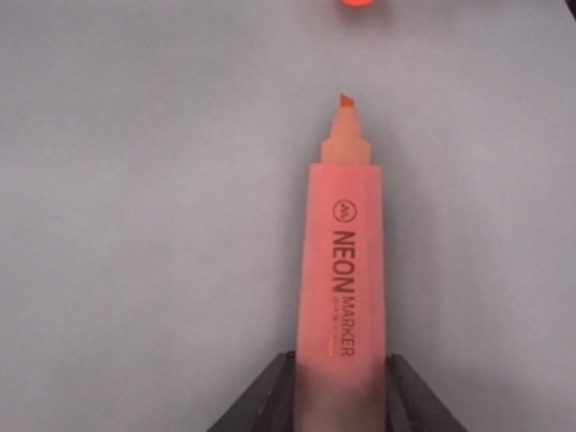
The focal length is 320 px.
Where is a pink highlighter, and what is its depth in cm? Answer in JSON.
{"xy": [348, 323], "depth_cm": 8.5}
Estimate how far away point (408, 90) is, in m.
0.135
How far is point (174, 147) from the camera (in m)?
0.124
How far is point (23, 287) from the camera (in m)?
0.104
